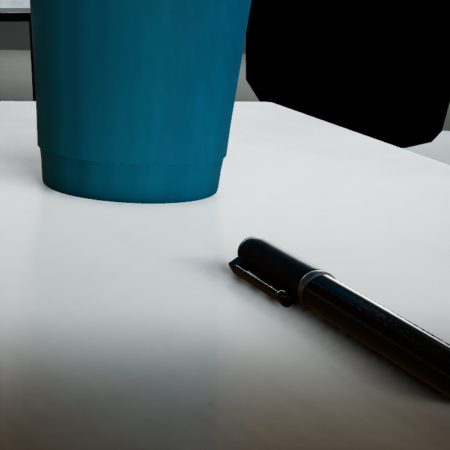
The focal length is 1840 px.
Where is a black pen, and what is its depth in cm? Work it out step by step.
Pixel: (321, 287)
Edges: (382, 354), (403, 318)
Size in the image = √((403 − 382)² + (354 − 318)²) = 42 px
True size ≈ 1.1 cm
Distance = focal length × true size / size in the image = 1840 × 1.1 / 42 = 48.2 cm
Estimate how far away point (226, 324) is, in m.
0.50
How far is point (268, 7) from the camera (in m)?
2.09
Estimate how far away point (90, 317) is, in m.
0.49
